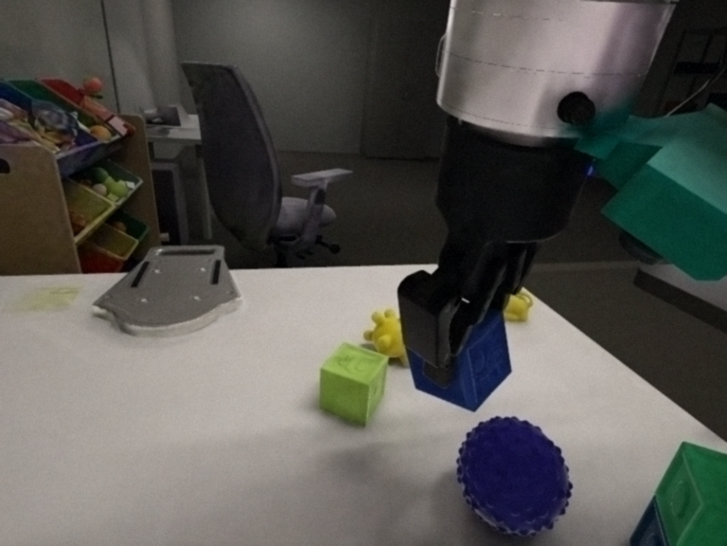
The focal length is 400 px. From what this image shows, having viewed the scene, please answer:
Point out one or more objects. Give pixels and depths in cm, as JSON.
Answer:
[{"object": "lime green block", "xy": [363, 382], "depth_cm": 38.6}, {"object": "chair", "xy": [240, 199], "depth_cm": 144.7}, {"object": "grey metal plate", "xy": [167, 298], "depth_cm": 57.0}, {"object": "purple ball", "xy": [506, 484], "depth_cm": 28.5}]

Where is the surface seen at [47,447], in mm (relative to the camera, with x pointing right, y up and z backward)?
(-280, -155, -355)

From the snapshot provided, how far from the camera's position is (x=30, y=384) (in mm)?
423

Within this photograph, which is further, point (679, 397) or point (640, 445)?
point (679, 397)

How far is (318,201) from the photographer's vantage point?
1.363 meters

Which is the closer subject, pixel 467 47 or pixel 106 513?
pixel 467 47

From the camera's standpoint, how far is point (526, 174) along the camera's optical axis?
0.178 meters

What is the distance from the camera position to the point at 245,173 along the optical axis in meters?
1.405

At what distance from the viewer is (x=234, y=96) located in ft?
4.211

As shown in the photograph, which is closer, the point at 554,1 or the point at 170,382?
the point at 554,1

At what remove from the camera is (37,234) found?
3.010ft

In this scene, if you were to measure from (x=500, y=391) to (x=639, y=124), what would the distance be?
0.366 m

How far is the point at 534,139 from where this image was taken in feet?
0.574

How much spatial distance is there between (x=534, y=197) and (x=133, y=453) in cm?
38.5

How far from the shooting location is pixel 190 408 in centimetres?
41.1

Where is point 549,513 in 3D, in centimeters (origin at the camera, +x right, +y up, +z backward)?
(13.2, -17.0, -28.4)

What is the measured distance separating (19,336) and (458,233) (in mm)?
561

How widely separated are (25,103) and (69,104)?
207mm
